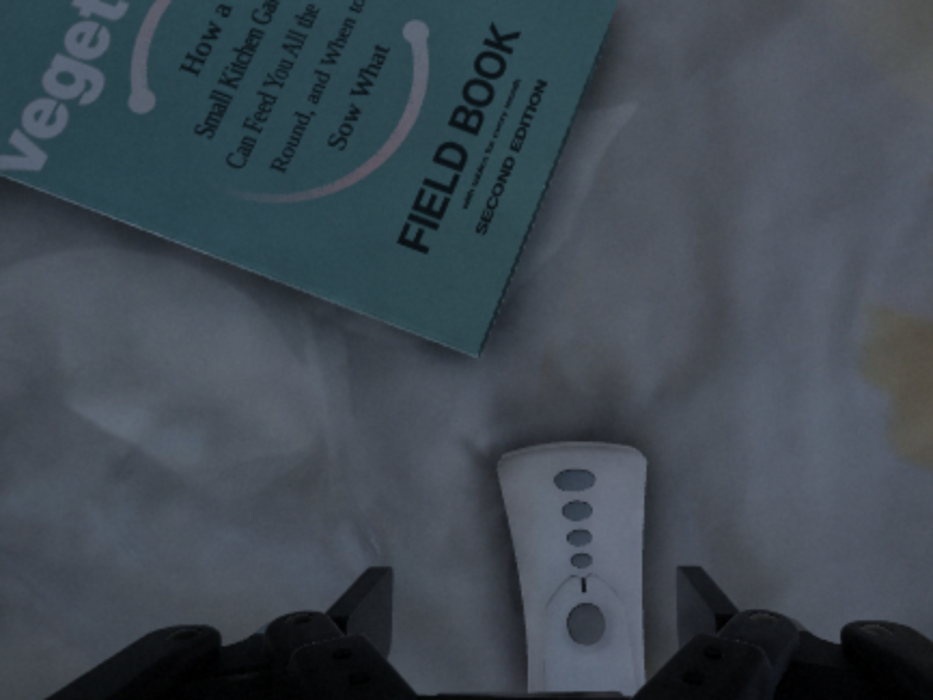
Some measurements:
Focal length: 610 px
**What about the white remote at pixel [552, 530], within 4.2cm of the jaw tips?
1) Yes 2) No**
2

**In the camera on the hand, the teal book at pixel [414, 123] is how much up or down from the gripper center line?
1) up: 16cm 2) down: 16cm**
1

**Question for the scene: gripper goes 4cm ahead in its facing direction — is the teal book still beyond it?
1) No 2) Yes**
2

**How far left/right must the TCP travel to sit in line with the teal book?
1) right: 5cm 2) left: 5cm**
2

